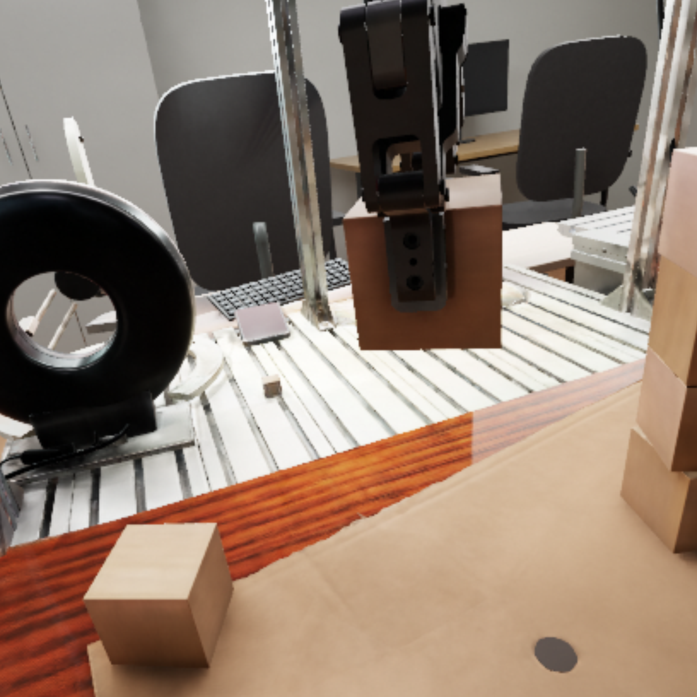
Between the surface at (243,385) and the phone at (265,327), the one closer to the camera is the surface at (243,385).
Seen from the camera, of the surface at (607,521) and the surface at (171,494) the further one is the surface at (171,494).
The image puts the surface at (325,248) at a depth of 169.6 cm.
